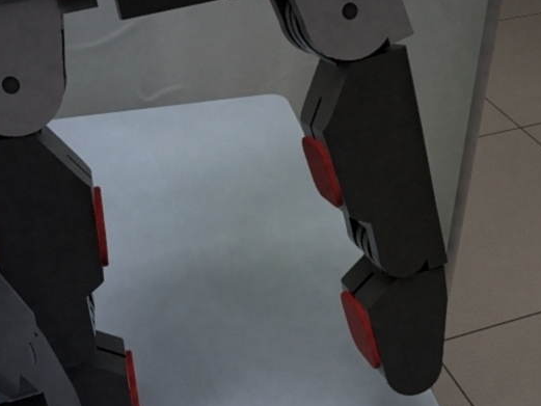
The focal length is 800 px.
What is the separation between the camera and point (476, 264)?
64.81 inches

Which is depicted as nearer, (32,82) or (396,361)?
(32,82)

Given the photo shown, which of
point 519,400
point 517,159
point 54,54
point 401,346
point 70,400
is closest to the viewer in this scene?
point 70,400

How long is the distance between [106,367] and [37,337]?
3.13 inches

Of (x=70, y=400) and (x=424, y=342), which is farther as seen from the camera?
(x=424, y=342)

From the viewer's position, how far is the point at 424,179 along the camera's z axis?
31.0 centimetres

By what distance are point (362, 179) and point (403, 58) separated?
4.7 cm

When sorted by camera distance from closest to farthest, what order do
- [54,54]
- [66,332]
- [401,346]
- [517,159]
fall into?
[54,54], [66,332], [401,346], [517,159]

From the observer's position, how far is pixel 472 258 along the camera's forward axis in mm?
1662

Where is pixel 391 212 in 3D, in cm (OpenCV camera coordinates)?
(4.7, 0.4, 31.0)

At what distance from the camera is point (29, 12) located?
266 mm

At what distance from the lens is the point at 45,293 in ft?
0.945

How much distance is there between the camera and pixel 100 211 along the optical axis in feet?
0.953

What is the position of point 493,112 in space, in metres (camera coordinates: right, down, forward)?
(0.598, -0.241, 2.147)

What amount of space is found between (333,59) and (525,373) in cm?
123.4

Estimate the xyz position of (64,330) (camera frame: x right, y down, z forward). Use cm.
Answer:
(-7.6, 4.7, 29.3)

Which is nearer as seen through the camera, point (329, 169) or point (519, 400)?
point (329, 169)

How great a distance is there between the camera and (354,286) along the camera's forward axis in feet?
1.120

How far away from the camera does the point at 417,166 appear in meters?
0.308

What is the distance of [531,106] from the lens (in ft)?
7.123

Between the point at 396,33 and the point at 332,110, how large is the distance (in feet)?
0.118

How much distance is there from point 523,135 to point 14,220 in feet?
6.325

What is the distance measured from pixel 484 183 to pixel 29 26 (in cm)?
171.7
